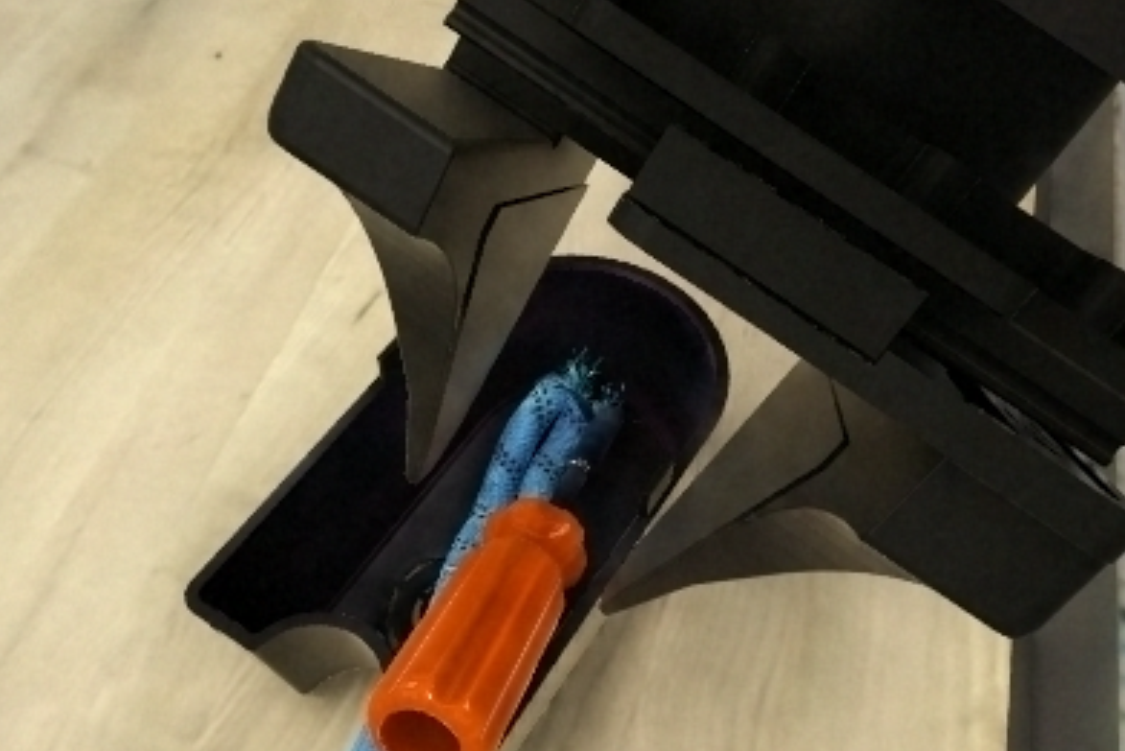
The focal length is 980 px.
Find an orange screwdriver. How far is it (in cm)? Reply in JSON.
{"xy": [447, 743], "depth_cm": 21.8}
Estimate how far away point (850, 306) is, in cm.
9.3
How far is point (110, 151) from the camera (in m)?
0.46
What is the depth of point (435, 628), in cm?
21.8
